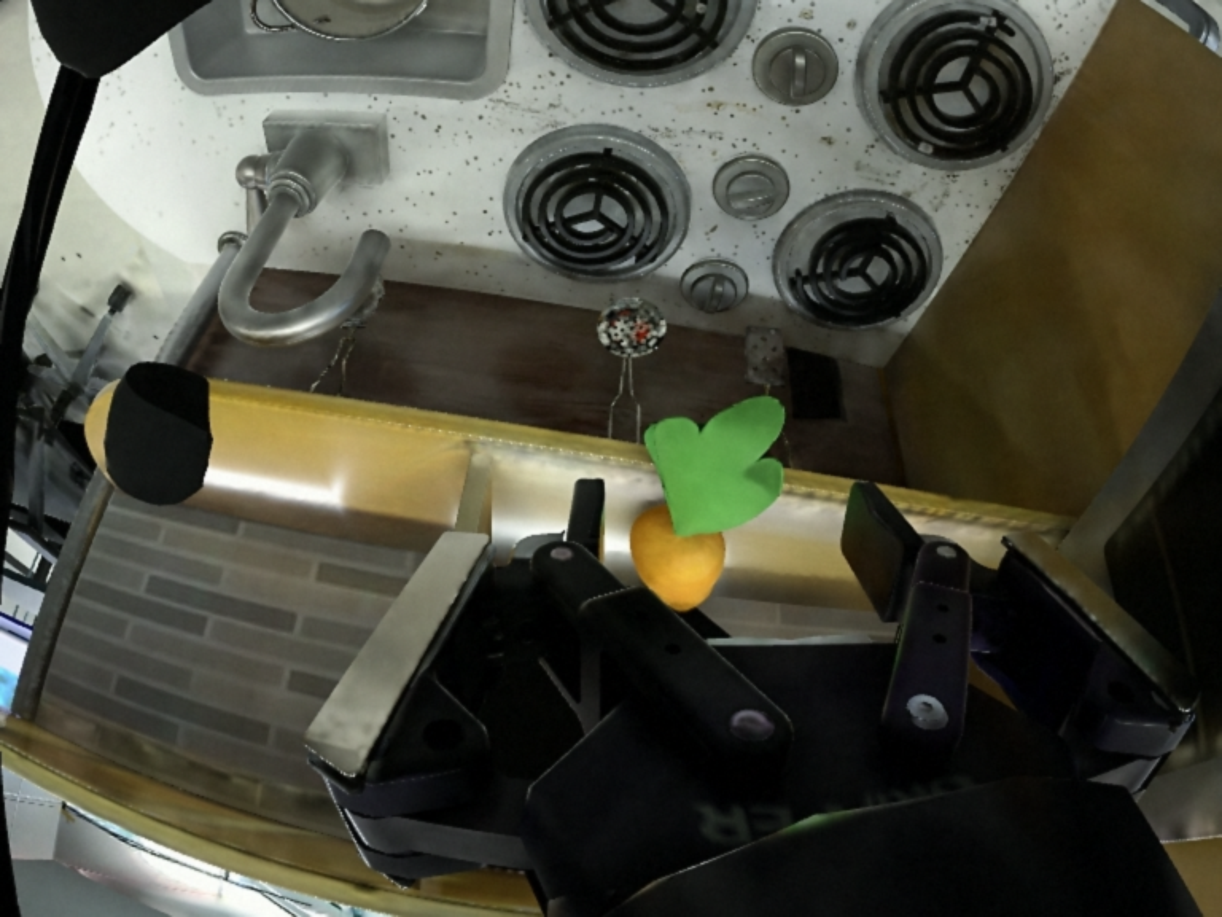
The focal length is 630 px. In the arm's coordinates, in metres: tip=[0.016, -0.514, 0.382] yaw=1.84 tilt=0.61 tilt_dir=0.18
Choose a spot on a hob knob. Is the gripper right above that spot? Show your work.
Hob knob: at (801, 78)
Where the gripper would land: (704, 77)
Error right in the image ~ 0.055 m
Error up in the image ~ 0.015 m
Image right, in the arm's axes = (cos(yaw), sin(yaw)) = (cos(1.84), sin(1.84)) = (-0.266, 0.964)
Image up, in the arm's axes = (-sin(yaw), cos(yaw)) = (-0.964, -0.266)
Move = error right * image right + error up * image up = 0.055 * (-0.266, 0.964) + 0.015 * (-0.964, -0.266) = (-0.029, 0.049) m
Goal = tip + move = (0.016, -0.514) + (-0.029, 0.049) = (-0.013, -0.465) m
Length of the move = sqrt((-0.029)**2 + 0.049**2) = 0.057 m
Lined up (within 0.02 m)? 0.057 >= 0.02, so no
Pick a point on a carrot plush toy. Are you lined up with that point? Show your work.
Carrot plush toy: at (708, 476)
Where the gripper would land: (704, 77)
Error right in the image ~ 0.001 m
Error up in the image ~ -0.042 m
Image right, in the arm's axes = (cos(yaw), sin(yaw)) = (cos(1.84), sin(1.84)) = (-0.266, 0.964)
Image up, in the arm's axes = (-sin(yaw), cos(yaw)) = (-0.964, -0.266)
Move = error right * image right + error up * image up = 0.001 * (-0.266, 0.964) + (-0.042) * (-0.964, -0.266) = (0.040, 0.012) m
Goal = tip + move = (0.016, -0.514) + (0.040, 0.012) = (0.056, -0.502) m
Length of the move = sqrt(0.040**2 + 0.012**2) = 0.042 m
Lined up (within 0.02 m)? 0.042 >= 0.02, so no
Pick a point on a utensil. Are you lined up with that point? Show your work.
Utensil: at (634, 308)
Where the gripper would land: (704, 77)
Error right in the image ~ -0.036 m
Error up in the image ~ -0.149 m
Image right, in the arm's axes = (cos(yaw), sin(yaw)) = (cos(1.84), sin(1.84)) = (-0.266, 0.964)
Image up, in the arm's axes = (-sin(yaw), cos(yaw)) = (-0.964, -0.266)
Move = error right * image right + error up * image up = -0.036 * (-0.266, 0.964) + (-0.149) * (-0.964, -0.266) = (0.153, 0.005) m
Goal = tip + move = (0.016, -0.514) + (0.153, 0.005) = (0.169, -0.509) m
Length of the move = sqrt(0.153**2 + 0.005**2) = 0.153 m
Lined up (within 0.02 m)? 0.153 >= 0.02, so no
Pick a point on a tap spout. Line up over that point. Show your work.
Tap spout: at (245, 274)
Where the gripper would land: (704, 77)
Error right in the image ~ -0.250 m
Error up in the image ~ -0.044 m
Image right, in the arm's axes = (cos(yaw), sin(yaw)) = (cos(1.84), sin(1.84)) = (-0.266, 0.964)
Image up, in the arm's axes = (-sin(yaw), cos(yaw)) = (-0.964, -0.266)
Move = error right * image right + error up * image up = -0.250 * (-0.266, 0.964) + (-0.044) * (-0.964, -0.266) = (0.109, -0.229) m
Goal = tip + move = (0.016, -0.514) + (0.109, -0.229) = (0.125, -0.743) m
Length of the move = sqrt(0.109**2 + (-0.229)**2) = 0.254 m
Lined up before moving (within 0.02 m)? 0.254 >= 0.02, so no
